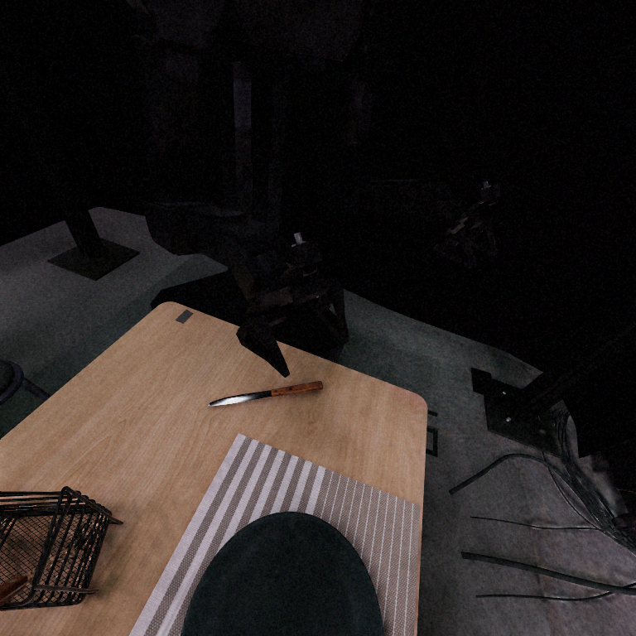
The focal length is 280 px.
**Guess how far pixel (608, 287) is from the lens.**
0.983 m

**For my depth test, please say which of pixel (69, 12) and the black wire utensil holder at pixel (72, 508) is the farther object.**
Pixel (69, 12)

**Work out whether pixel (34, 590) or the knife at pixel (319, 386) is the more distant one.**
The knife at pixel (319, 386)

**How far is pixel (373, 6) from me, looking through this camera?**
0.516 m

